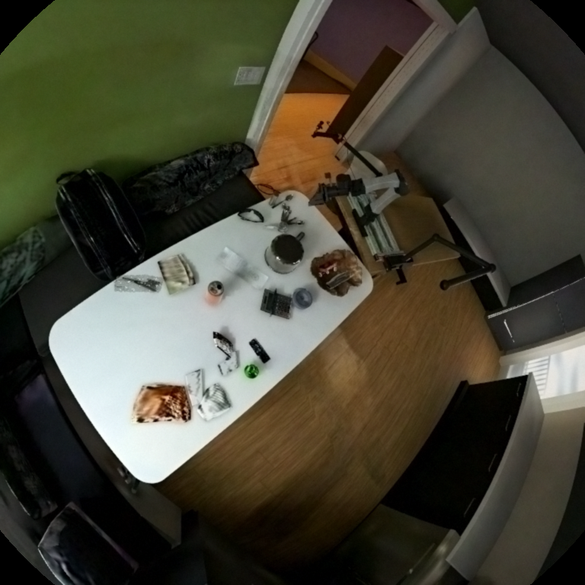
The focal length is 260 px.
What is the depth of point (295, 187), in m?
2.44
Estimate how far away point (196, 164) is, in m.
1.29
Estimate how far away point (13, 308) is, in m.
0.81
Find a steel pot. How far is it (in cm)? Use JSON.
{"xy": [283, 263], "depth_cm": 113.6}
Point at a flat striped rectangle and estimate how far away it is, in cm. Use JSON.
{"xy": [174, 267], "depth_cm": 102.5}
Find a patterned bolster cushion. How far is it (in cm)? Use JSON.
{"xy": [156, 183], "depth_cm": 117.8}
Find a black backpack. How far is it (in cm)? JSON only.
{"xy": [115, 235], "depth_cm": 94.7}
